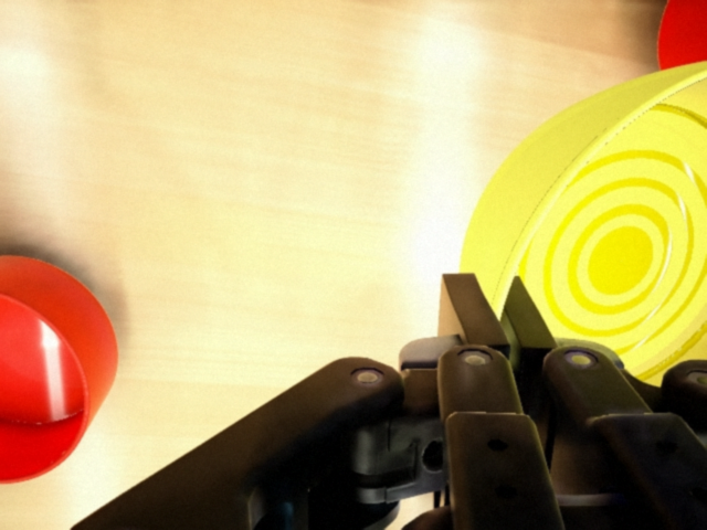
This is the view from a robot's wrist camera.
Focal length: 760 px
How distant is the point at [168, 284] from the point at [664, 483] (cm)?
Around 22.9 cm.
Find the distance between the point at [331, 488] and the camera. Answer in cm.
Around 13.0 cm.
Compute the depth of the point at [445, 319] in camera coordinates. Answer in cm.
The camera is 16.1 cm from the point at [445, 319].
